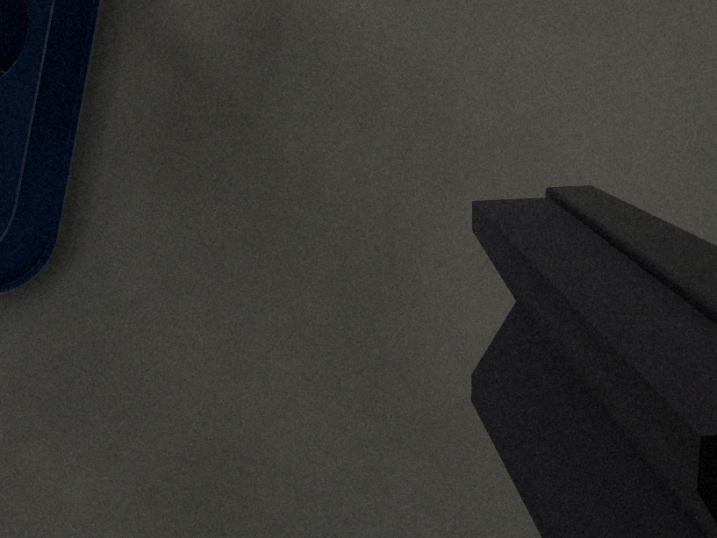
Pixel <567, 461> sits 85 mm from the camera.
Along the camera's viewing axis, pixel <554, 77> is 268 mm out.
A straight line from pixel <501, 10> to pixel <391, 442> would be 109 mm long.
